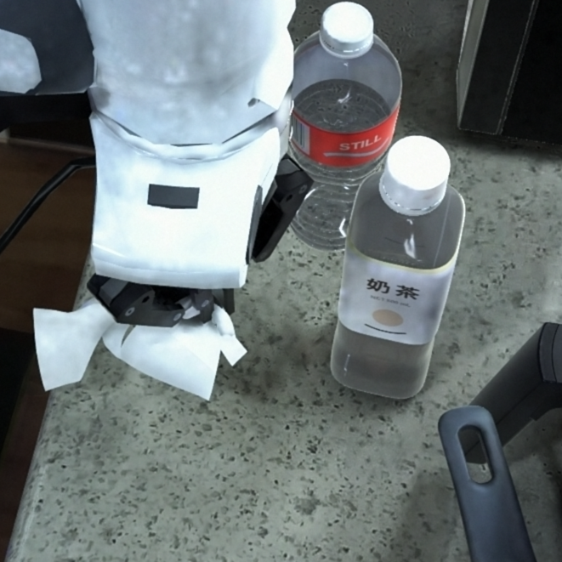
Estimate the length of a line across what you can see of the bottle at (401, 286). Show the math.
Physical size ≈ 5.6 cm
Edges: (342, 274), (447, 296)
Apparent size = √((447 − 342)² + (296 − 274)²) = 107 px
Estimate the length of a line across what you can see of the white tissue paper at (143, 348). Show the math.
Physical size ≈ 12.3 cm
Edges: (36, 350), (243, 347)
Apparent size = √((243 − 36)² + (350 − 347)²) = 207 px
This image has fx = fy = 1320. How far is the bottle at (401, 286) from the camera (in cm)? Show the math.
Distance = focal length × physical size ÷ apparent size = 1320 × 5.6 ÷ 107 = 69.1 cm
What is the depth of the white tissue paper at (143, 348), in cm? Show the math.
Distance = focal length × physical size ÷ apparent size = 1320 × 12.3 ÷ 207 = 78.4 cm
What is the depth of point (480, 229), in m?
0.866
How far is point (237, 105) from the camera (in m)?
0.523
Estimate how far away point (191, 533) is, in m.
0.768
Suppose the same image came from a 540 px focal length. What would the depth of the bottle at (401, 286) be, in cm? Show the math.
Distance = focal length × physical size ÷ apparent size = 540 × 5.6 ÷ 107 = 28.3 cm
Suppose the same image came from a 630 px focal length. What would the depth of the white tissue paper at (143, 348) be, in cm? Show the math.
Distance = focal length × physical size ÷ apparent size = 630 × 12.3 ÷ 207 = 37.4 cm
